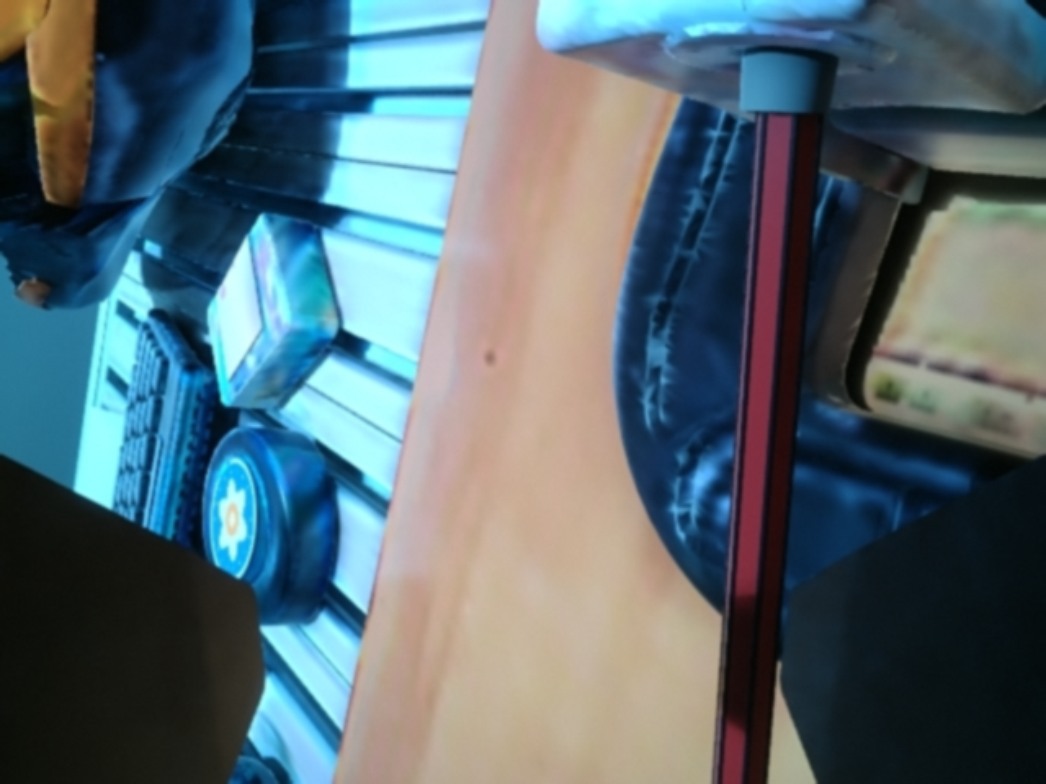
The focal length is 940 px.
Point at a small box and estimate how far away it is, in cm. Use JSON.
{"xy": [298, 319], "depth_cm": 34.0}
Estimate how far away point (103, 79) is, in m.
0.317
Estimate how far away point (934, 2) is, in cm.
8.6
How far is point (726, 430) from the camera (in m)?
0.175
